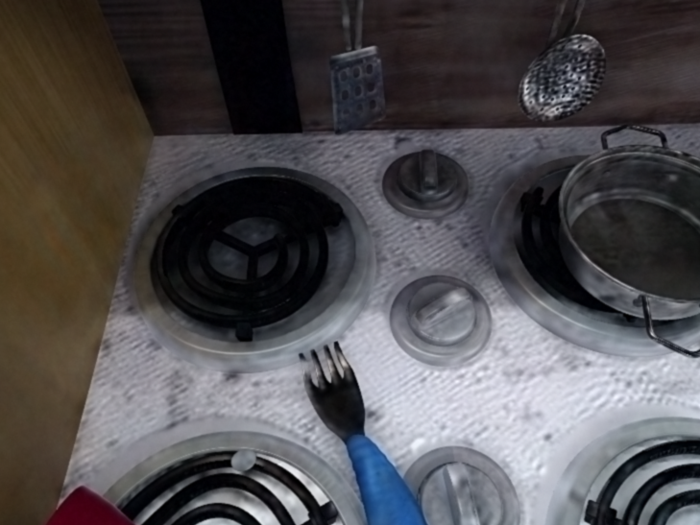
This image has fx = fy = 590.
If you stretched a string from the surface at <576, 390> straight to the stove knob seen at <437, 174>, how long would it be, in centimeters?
approximately 14.9 centimeters
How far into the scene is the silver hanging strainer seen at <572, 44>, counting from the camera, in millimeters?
approximately 283 millimeters
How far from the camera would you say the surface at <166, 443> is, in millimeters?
approximately 283 millimeters
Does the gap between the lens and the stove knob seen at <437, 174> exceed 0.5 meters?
no
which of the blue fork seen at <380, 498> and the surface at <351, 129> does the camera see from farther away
the surface at <351, 129>
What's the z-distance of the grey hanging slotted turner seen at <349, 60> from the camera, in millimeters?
approximately 302 millimeters
